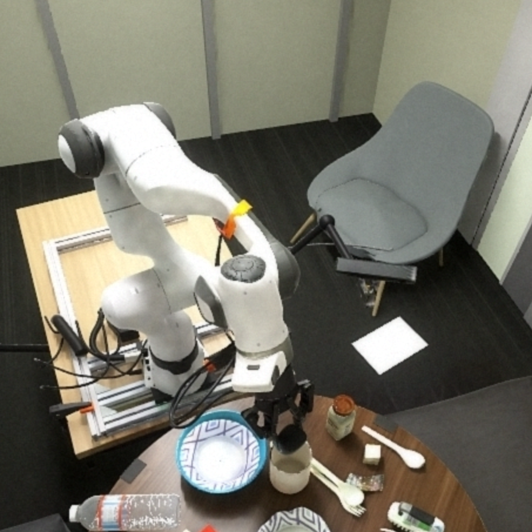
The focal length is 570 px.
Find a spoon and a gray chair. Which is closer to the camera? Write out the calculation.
Spoon: at (347, 489), depth ≈ 112.1 cm
Gray chair: at (415, 217), depth ≈ 274.5 cm
Comparison: 112.1 < 274.5
Closer to the camera: spoon
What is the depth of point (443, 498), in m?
1.129
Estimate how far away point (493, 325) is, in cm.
275.3
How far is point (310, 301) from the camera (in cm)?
279.4
